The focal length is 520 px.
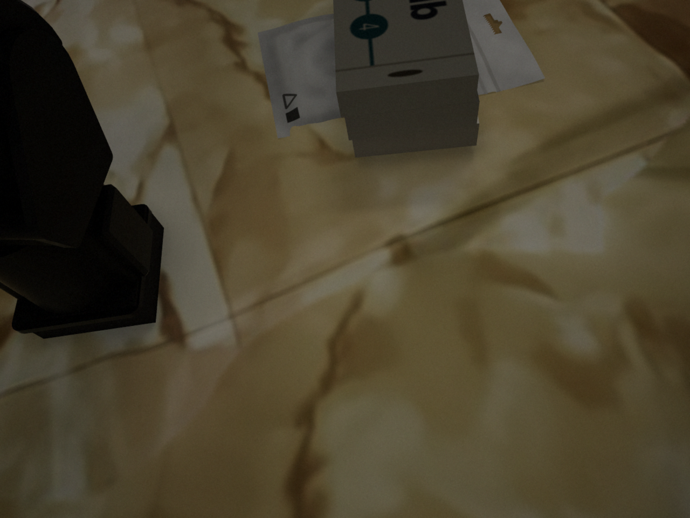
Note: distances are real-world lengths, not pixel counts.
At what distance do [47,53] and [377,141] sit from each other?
160 mm

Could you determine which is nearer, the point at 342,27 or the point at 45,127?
the point at 45,127

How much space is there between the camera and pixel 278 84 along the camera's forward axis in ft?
1.12

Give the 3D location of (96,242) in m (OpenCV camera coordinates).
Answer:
(-0.107, -0.007, 0.225)

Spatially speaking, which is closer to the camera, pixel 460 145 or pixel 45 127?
pixel 45 127

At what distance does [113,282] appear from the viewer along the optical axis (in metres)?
0.25

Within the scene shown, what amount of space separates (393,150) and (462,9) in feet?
0.26

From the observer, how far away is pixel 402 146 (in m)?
0.29

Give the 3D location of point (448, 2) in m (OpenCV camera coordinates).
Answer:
(0.054, -0.134, 0.273)

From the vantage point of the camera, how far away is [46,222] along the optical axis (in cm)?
18.4

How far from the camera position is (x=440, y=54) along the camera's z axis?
0.838 ft

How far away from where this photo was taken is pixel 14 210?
0.614 ft

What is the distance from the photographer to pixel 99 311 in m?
0.25

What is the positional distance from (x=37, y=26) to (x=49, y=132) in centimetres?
4.0

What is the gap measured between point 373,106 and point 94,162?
13.2cm

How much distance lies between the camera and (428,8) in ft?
0.90

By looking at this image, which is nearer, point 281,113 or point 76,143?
point 76,143

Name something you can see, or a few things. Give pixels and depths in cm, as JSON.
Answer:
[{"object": "usb hub box", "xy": [455, 115], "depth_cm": 26.9}]
